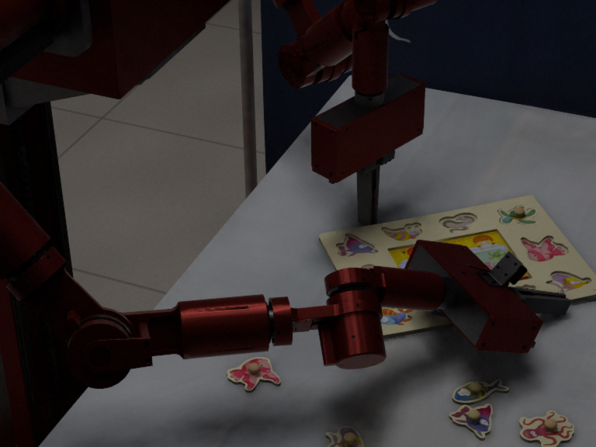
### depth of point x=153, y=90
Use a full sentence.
Along the camera's viewing axis, point x=153, y=90 is 3.61 m out.

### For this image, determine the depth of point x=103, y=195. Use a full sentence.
Point x=103, y=195 sits 3.19 m from the camera.

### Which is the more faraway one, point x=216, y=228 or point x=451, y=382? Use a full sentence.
Seen from the camera, of point x=216, y=228 and point x=451, y=382 the further one is point x=216, y=228.

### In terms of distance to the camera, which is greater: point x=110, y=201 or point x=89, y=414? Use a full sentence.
In terms of distance to the camera, between point x=110, y=201 and point x=89, y=414 the larger belongs to point x=110, y=201.

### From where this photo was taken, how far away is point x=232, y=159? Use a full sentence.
In camera coordinates, point x=232, y=159 has a depth of 3.32 m.

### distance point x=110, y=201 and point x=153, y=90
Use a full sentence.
distance from point x=110, y=201 to point x=153, y=90 is roughly 0.54 m

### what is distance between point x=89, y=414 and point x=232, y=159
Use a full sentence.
The straight-line distance between point x=89, y=414 and point x=232, y=159 is 1.89 m.

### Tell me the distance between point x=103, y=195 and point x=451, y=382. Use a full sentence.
The real-world distance between point x=103, y=195 and point x=451, y=382 is approximately 1.82 m.

